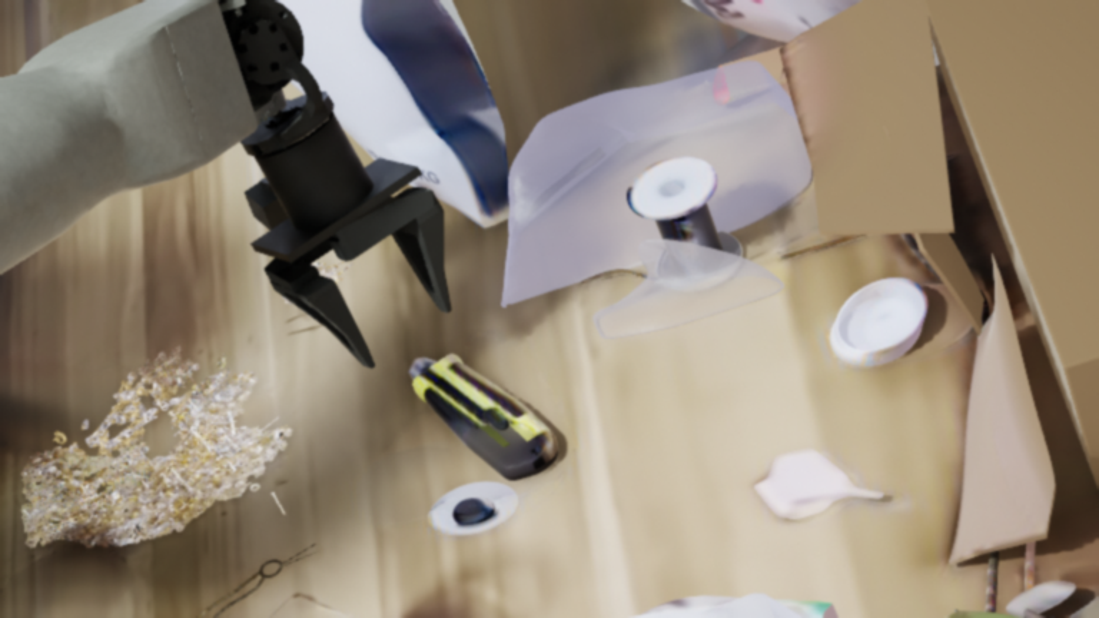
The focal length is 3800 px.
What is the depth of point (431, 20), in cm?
250.9
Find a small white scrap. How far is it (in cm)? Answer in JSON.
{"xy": [803, 495], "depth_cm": 229.2}
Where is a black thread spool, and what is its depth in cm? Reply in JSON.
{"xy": [680, 183], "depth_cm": 246.8}
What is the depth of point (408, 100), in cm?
254.4
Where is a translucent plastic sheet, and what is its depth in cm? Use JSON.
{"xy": [578, 176], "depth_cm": 257.2}
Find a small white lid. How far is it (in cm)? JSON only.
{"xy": [887, 305], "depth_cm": 240.4}
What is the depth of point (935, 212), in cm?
230.5
